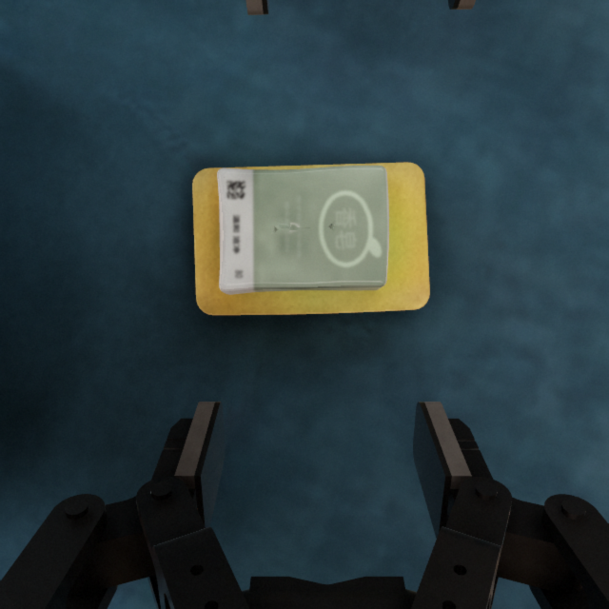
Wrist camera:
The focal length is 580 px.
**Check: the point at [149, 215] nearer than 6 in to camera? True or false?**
False

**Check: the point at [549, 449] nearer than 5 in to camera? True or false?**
False

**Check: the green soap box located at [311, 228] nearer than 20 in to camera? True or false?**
True

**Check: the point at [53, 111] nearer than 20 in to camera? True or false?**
True

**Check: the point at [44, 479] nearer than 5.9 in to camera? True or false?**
False

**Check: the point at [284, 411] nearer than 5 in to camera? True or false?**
False

